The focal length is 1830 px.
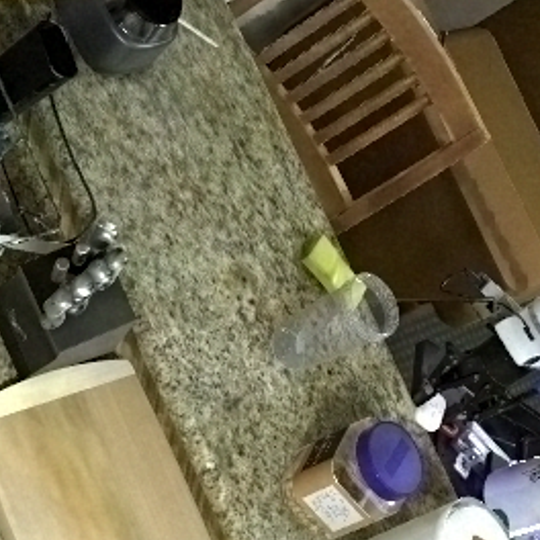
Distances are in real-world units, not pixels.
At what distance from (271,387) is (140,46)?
0.54m

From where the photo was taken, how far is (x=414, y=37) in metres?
3.25

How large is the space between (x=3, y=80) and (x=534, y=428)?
1429mm

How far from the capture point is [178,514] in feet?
8.54

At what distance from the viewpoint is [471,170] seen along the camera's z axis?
3.80m

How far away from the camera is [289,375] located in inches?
108.21

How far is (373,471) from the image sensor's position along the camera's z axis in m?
2.53

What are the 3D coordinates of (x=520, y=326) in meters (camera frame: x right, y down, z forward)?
(0.337, 0.076, 2.452)

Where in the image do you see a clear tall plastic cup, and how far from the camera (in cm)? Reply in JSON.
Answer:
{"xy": [326, 332], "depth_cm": 265.9}

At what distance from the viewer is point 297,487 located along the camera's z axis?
260.0 centimetres

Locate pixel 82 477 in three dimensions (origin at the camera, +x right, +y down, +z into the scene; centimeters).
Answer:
(-25.7, 28.5, 250.7)

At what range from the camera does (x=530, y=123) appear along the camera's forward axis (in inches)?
175.85

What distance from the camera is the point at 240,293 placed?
2.74m

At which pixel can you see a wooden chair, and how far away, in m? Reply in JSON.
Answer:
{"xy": [399, 27], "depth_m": 3.247}

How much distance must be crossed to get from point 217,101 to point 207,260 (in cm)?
30.1
